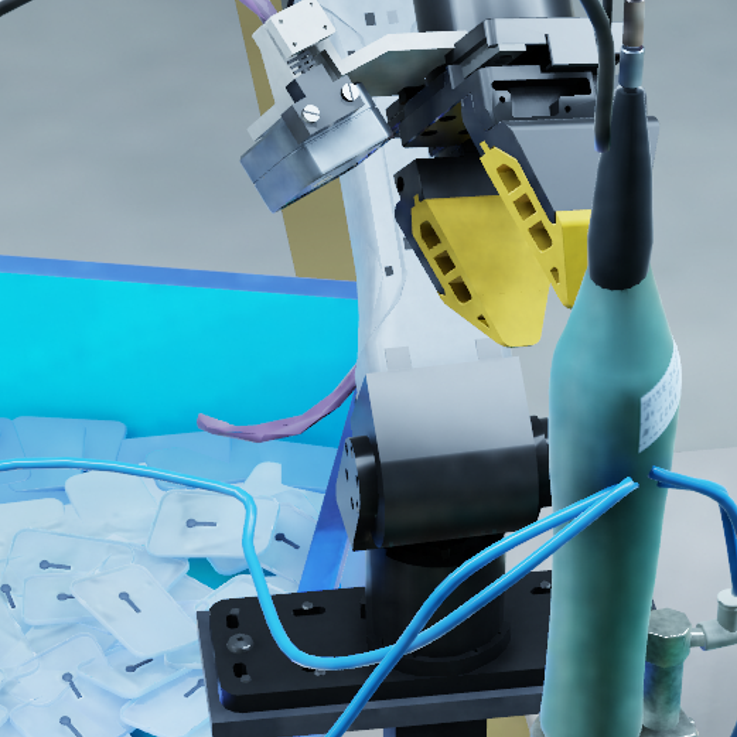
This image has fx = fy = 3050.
- How much farther away does point x=140, y=378 sit than point x=563, y=17? Tell me briefly.
- Behind point x=563, y=17, at a greater camera distance, sits point x=140, y=378, by 87.8 centimetres.
- How much farther away does point x=253, y=440 sit than point x=558, y=539? Tell me briefly.
- Behind point x=558, y=539, at a greater camera distance, sits point x=253, y=440, by 41.0 centimetres.
- Which has the lower depth value, point x=618, y=467 or point x=57, y=576? Tell me briefly.
- Weighing point x=618, y=467 against point x=57, y=576 for camera distance, the nearer is point x=618, y=467.
- How far away does point x=343, y=154 sit from the point where this was shot? Tell me briefly.
- The range from the camera to point x=343, y=154 is 105.5 centimetres.
- Next, the distance between point x=140, y=378 and point x=343, y=154. Tell me briefly.
- Measured point to point, point x=140, y=378 and point x=343, y=154 are 89.6 centimetres apart.
- How far is point x=558, y=539 from point x=253, y=440? Tell me briefly.
- As the crow flies, point x=558, y=539 to point x=253, y=440 is 42.4 centimetres.
